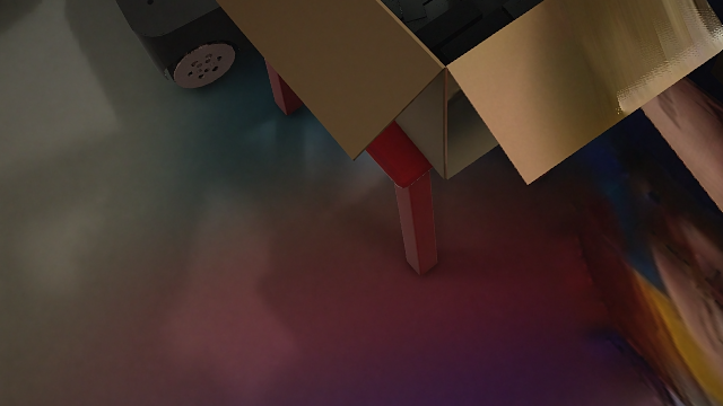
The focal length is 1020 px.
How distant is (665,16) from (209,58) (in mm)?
1107

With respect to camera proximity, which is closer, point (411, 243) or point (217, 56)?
point (411, 243)

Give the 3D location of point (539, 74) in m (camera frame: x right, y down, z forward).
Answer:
(0.208, -0.150, 1.191)

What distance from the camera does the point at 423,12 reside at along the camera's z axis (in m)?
1.323

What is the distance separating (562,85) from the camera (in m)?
1.194

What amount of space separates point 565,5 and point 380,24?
0.220m

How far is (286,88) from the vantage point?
2.013m

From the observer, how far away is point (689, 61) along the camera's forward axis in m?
1.211

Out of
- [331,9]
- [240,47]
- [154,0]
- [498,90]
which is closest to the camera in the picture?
[498,90]

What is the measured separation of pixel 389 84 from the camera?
3.969 feet

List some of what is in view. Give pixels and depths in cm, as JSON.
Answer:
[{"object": "red stool", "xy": [388, 157], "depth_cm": 156.9}]

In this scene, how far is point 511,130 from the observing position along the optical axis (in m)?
1.186

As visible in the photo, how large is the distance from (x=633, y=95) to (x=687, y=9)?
123mm

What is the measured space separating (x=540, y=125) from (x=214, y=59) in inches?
41.81

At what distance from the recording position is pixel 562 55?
1194 mm

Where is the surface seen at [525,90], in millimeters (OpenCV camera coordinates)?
(192, -131, 1189)

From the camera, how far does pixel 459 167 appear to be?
5.028 feet

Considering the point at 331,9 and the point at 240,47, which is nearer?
the point at 331,9
